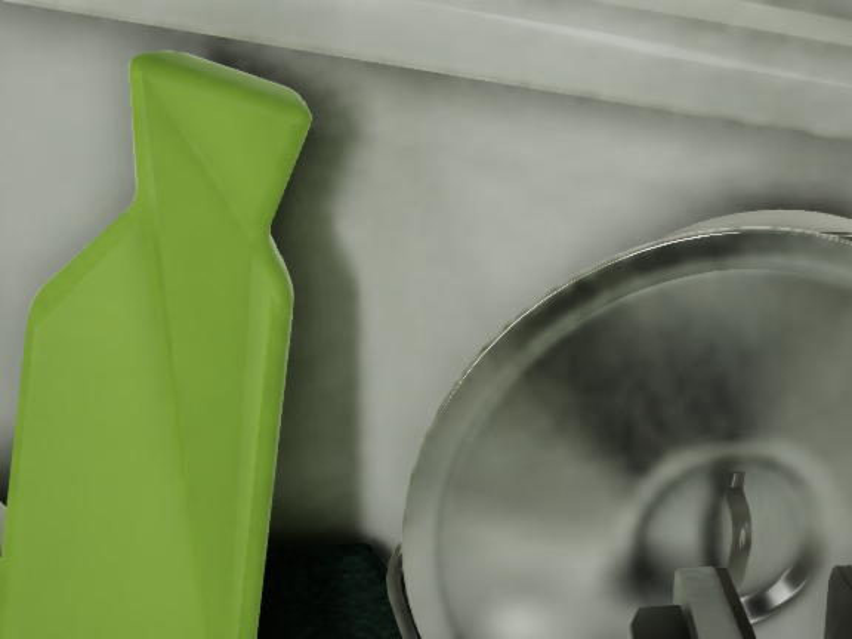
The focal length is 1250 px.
<question>Ignoring left-right and up-down, how far ahead of the fingers along the gripper's axis is the lime green slab seen at (116, 454)? No need to be exact.</question>
<answer>Around 4 centimeters to go.</answer>
<question>Horizontal and vertical move so the jaws point at the lime green slab seen at (116, 454)? No need to be exact.</question>
<answer>Approximately 10 centimeters to the left and 1 centimeter up.</answer>
<question>What's the lateral misalignment of the point at (303, 398) relative to the jaws? No need to be exact.</question>
<answer>7 centimeters to the left to line up with the point at (303, 398).</answer>
<question>How much distance separates the camera from the point at (303, 398)? No need to be exact.</question>
<answer>The point at (303, 398) sits about 23 centimeters away.</answer>
<question>What is the depth gap between the gripper fingertips and the point at (732, 219), along the approach direction only? No need to be exact.</question>
<answer>About 6 centimeters, forward only.</answer>
